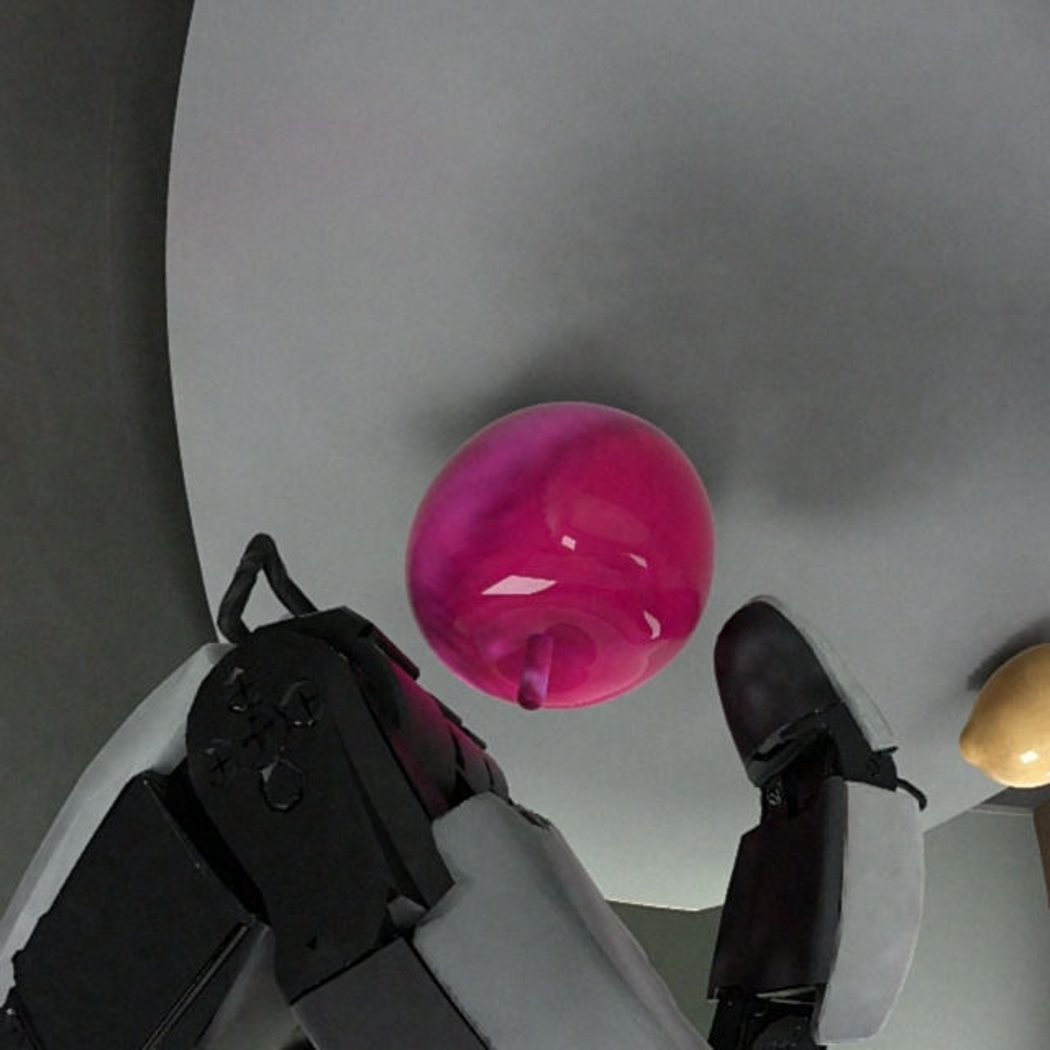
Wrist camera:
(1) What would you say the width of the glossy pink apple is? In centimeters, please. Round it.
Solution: 7 centimetres
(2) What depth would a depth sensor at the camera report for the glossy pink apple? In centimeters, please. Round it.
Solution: 11 centimetres
